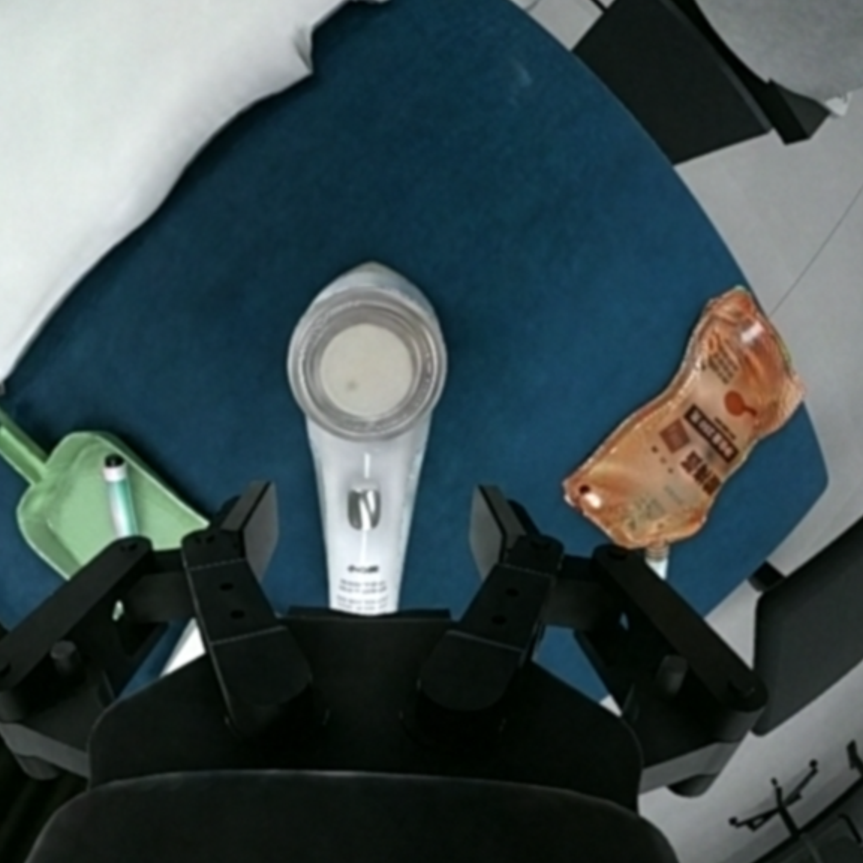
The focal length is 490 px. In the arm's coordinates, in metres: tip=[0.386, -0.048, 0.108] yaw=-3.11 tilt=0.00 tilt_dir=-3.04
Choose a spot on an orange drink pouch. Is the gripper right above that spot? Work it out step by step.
Orange drink pouch: pixel (676, 430)
Spot straight below the gripper: (374, 475)
Offset right in the image ~ 0.186 m
Offset up in the image ~ 0.001 m
Image right, in the arm's axes = (cos(yaw), sin(yaw)) = (cos(-3.11), sin(-3.11)) = (-1.000, -0.032)
Image up, in the arm's axes = (-sin(yaw), cos(yaw)) = (0.032, -1.000)
Move = offset right * image right + offset up * image up = 0.186 * (-1.000, -0.032) + 0.001 * (0.032, -1.000) = (-0.186, -0.007) m
Goal = tip + move = (0.386, -0.048) + (-0.186, -0.007) = (0.200, -0.055) m
Distance to move = sqrt((-0.186)**2 + (-0.007)**2) = 0.186 m
Lined up (within 0.02 m)? 0.186 >= 0.02, so no
